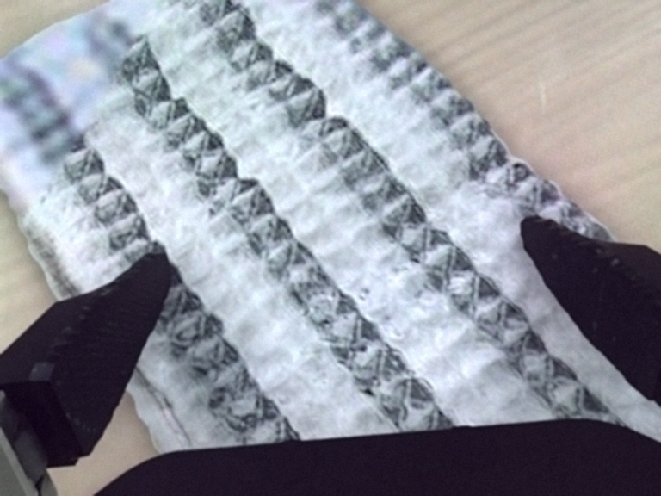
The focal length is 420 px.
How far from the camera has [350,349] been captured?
0.119 meters

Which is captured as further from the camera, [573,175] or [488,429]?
[573,175]

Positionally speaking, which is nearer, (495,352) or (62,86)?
(495,352)

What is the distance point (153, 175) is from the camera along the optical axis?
0.456ft

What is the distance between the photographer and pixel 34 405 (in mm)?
70

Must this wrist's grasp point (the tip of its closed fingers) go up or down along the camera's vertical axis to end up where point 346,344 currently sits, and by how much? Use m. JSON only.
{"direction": "down", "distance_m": 0.033}

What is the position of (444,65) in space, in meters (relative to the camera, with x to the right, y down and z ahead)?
(0.041, -0.066, 0.152)

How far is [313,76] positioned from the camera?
14.1 centimetres

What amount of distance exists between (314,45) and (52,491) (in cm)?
13.8

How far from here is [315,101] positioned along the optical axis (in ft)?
0.455

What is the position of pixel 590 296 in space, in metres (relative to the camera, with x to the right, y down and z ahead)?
(0.055, 0.010, 0.089)

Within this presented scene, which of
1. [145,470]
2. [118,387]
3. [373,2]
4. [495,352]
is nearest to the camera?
[145,470]

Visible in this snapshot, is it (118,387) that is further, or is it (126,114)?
(126,114)

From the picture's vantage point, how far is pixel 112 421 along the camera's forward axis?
0.122 metres

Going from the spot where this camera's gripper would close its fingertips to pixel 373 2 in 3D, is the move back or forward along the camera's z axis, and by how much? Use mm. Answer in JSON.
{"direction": "forward", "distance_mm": 23}

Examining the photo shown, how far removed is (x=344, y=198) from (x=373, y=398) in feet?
0.191

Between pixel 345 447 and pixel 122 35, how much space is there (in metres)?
0.160

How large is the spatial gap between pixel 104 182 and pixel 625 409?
0.169 metres

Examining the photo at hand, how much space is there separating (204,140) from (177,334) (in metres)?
0.063

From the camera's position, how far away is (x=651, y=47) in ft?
0.493

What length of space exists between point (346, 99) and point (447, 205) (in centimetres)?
4.8

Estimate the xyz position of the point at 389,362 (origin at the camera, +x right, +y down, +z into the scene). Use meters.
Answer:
(0.016, 0.032, 0.117)

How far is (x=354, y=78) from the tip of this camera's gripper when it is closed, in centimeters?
5.2

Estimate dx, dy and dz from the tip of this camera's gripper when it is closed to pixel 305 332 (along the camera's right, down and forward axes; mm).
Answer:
(-11, 29, -17)

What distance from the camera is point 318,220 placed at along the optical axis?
5.00 inches

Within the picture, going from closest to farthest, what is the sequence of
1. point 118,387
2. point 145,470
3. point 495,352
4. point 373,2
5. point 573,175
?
point 145,470, point 118,387, point 495,352, point 573,175, point 373,2

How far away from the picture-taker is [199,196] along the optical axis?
5.34 inches
